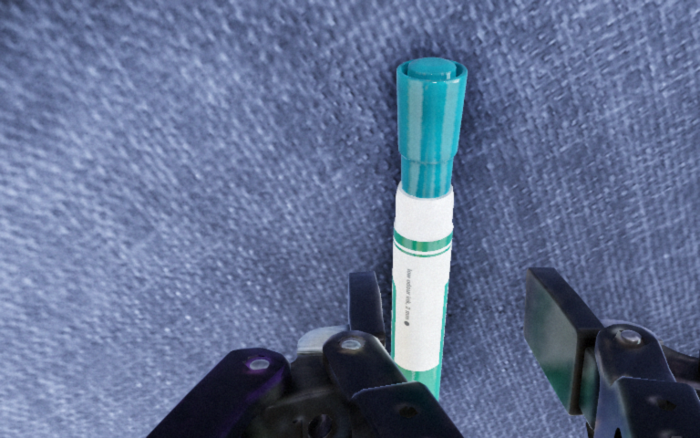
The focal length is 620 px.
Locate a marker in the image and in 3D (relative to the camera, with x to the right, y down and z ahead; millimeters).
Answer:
[424, 251], at (21, 9, 178)

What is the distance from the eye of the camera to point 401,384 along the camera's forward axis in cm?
10.4

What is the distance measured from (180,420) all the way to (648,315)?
0.576 ft

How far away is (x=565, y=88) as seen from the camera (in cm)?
17.2

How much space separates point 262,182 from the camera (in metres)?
0.184

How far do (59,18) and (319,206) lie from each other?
0.085 meters

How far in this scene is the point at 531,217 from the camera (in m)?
0.194

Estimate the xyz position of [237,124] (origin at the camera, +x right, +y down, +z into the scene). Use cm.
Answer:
(-3.1, -2.6, 17.4)

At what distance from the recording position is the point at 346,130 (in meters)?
0.176

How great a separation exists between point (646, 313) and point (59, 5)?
0.672 ft

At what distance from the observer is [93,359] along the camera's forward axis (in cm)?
21.9

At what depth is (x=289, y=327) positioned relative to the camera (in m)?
0.215

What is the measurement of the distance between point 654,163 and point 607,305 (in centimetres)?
5.5

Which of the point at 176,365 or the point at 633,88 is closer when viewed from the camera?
the point at 633,88

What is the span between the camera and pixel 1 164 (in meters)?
0.177

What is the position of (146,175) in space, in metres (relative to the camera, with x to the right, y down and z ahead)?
(-0.059, -0.013, 0.181)

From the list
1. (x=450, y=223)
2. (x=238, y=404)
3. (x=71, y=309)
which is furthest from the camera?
(x=71, y=309)

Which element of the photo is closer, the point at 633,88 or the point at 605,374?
the point at 605,374
